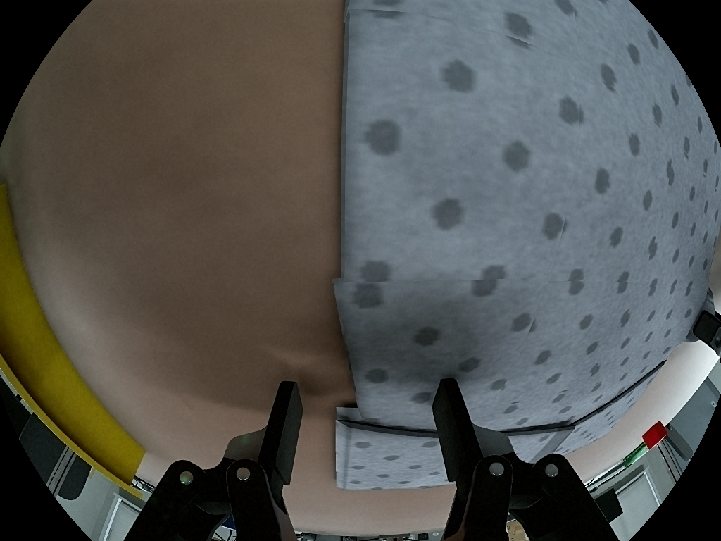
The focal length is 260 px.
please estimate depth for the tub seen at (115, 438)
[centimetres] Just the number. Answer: 16.1
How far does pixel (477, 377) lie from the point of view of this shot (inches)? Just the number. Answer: 3.7
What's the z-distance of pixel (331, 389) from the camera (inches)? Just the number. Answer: 4.1
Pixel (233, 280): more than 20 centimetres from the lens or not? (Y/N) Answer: N
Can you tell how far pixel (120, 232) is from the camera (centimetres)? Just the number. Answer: 7.2
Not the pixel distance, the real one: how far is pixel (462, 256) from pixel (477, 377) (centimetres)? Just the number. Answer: 5.7
